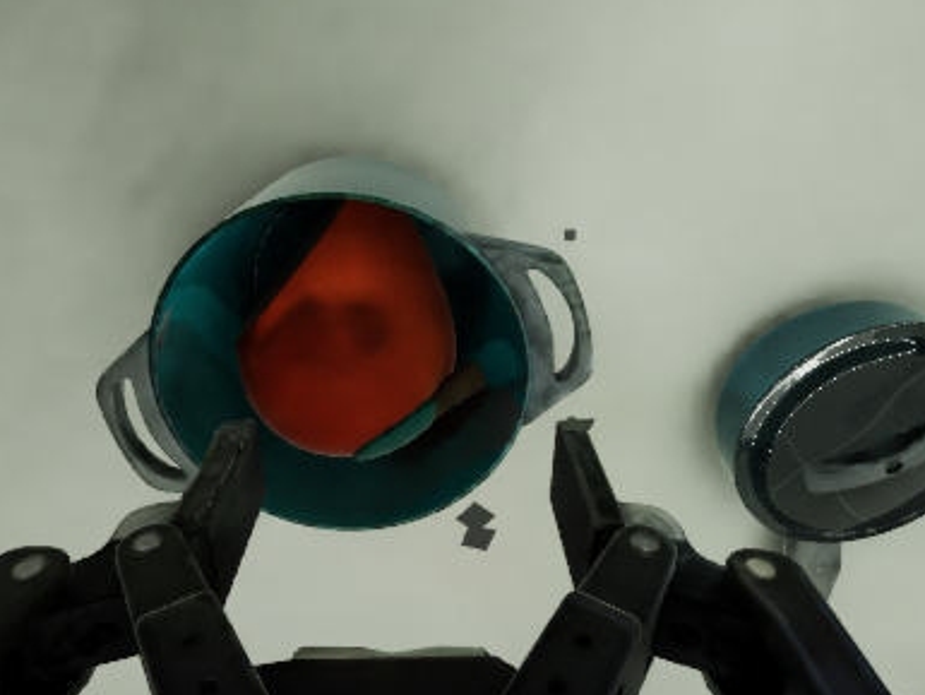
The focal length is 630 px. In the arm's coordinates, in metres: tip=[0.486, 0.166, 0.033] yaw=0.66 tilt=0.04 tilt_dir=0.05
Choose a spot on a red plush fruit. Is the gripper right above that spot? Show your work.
Red plush fruit: at (347, 337)
Where the gripper would land: (408, 374)
Offset right in the picture ~ -0.019 m
Offset up in the picture ~ 0.013 m
Picture right, in the arm's axes = (cos(yaw), sin(yaw)) = (cos(0.66), sin(0.66)) = (0.790, 0.613)
Picture up, in the arm's axes = (-sin(yaw), cos(yaw)) = (-0.613, 0.790)
Move = offset right * picture right + offset up * picture up = -0.019 * (0.790, 0.613) + 0.013 * (-0.613, 0.790) = (-0.023, -0.001) m
Target = tip + move = (0.486, 0.166) + (-0.023, -0.001) = (0.463, 0.165) m
Distance to move = sqrt((-0.023)**2 + (-0.001)**2) = 0.023 m
Lined up (within 0.02 m)? 0.023 >= 0.02, so no
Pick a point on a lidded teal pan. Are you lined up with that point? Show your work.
Lidded teal pan: at (830, 455)
Where the gripper would land: (408, 374)
Offset right in the picture ~ 0.176 m
Offset up in the picture ~ -0.061 m
Picture right, in the arm's axes = (cos(yaw), sin(yaw)) = (cos(0.66), sin(0.66)) = (0.790, 0.613)
Picture up, in the arm's axes = (-sin(yaw), cos(yaw)) = (-0.613, 0.790)
Move = offset right * picture right + offset up * picture up = 0.176 * (0.790, 0.613) + (-0.061) * (-0.613, 0.790) = (0.176, 0.060) m
Target = tip + move = (0.486, 0.166) + (0.176, 0.060) = (0.662, 0.226) m
Distance to move = sqrt(0.176**2 + 0.060**2) = 0.186 m
Lined up (within 0.02 m)? 0.186 >= 0.02, so no
